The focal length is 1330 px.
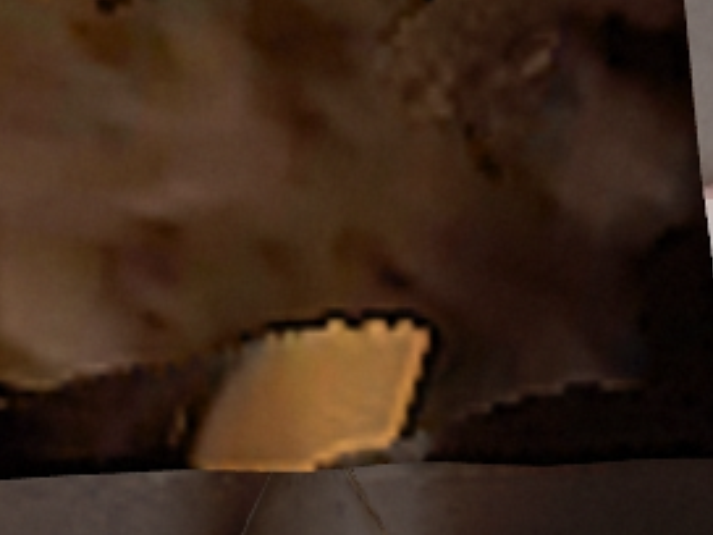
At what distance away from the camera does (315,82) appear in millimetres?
104

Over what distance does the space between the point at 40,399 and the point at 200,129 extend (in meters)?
0.024

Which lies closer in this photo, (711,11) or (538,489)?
(538,489)

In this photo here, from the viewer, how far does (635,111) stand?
100 mm

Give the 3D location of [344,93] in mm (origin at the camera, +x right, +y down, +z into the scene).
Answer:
(-1, -13, 104)

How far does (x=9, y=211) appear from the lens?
9.8cm

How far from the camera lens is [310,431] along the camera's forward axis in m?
0.099

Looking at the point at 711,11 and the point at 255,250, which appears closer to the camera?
the point at 255,250

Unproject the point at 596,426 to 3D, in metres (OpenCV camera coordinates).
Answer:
(0.018, 0.012, 0.099)

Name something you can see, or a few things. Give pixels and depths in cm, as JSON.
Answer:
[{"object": "wooden handled trowel", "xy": [386, 11], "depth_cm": 10.5}]

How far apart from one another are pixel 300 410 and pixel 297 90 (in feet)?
0.081

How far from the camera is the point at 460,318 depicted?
0.335ft

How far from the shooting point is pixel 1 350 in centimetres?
9.7

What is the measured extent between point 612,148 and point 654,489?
0.025 m

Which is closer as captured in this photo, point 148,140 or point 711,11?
point 148,140

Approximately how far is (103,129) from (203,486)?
0.093 ft

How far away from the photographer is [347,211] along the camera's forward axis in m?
0.103

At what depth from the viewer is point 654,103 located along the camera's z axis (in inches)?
3.94
